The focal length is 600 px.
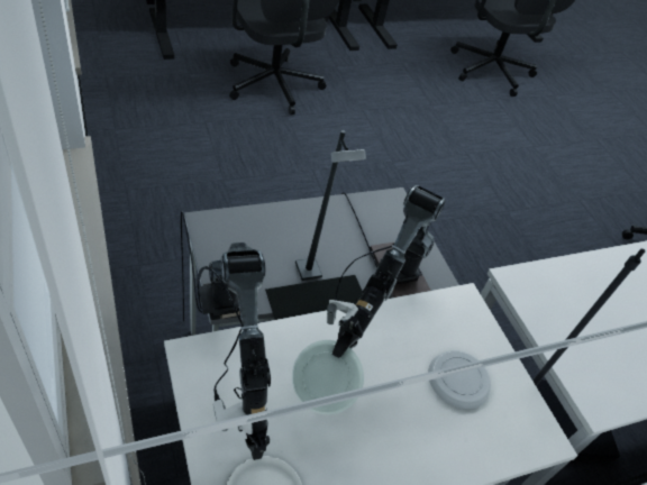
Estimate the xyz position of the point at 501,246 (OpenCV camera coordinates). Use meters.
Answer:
(0.940, 0.021, 3.201)

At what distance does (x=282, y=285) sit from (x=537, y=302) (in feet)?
2.733

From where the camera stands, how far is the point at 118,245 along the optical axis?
280.4 cm

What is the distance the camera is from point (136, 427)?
2.245 m

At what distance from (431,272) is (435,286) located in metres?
0.062

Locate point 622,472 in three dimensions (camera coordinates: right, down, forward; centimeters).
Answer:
(120.1, 92.2, 243.7)

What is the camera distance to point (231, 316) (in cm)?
180.4

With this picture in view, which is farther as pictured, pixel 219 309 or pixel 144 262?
pixel 144 262

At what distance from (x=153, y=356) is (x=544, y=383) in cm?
164.6

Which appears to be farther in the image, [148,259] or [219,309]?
[148,259]

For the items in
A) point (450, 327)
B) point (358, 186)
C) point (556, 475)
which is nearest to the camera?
point (450, 327)

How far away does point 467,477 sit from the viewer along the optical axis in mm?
1546

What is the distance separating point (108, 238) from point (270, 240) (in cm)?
114.1

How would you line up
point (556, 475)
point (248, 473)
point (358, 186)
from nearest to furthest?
point (248, 473)
point (556, 475)
point (358, 186)

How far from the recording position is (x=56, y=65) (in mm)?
2343

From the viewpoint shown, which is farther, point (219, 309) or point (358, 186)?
point (358, 186)

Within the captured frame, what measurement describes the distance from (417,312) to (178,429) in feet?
3.417

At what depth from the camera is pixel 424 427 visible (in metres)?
1.621

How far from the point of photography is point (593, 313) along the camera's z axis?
1.522 metres

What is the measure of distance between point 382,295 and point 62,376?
1.072 m

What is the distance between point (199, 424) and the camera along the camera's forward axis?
1.526 meters

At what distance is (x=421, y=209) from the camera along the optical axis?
5.216 feet

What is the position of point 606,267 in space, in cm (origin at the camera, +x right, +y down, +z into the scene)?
(99.7, 8.9, 214.2)
